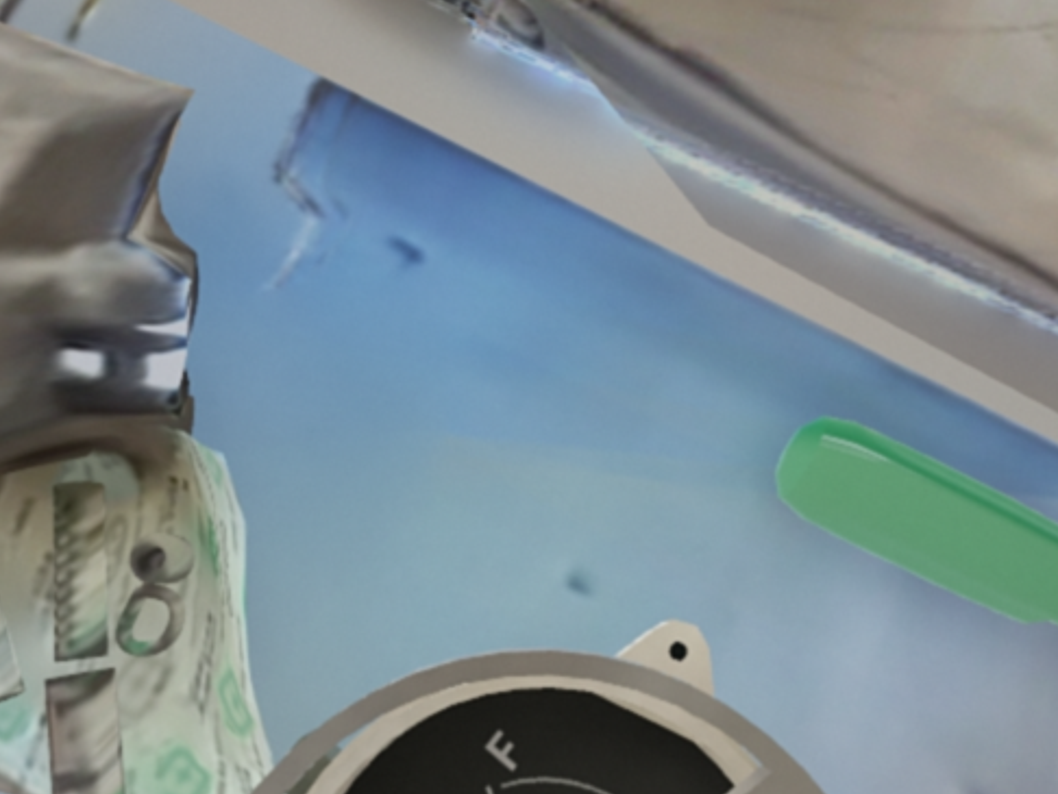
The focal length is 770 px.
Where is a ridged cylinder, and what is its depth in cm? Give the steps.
Location: (70, 629)
Endpoints: (79, 481), (81, 659)
Apparent size = sqrt((81 - 79)^2 + (659 - 481)^2) = 178 px
True size ≈ 3.8 cm
Distance = focal length * true size / apparent size = 770 * 3.8 / 178 = 16.4 cm
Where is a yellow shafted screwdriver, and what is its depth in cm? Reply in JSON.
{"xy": [1011, 566], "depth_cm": 15.2}
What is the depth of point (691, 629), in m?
0.134
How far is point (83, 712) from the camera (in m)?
0.157
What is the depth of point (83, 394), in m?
0.154
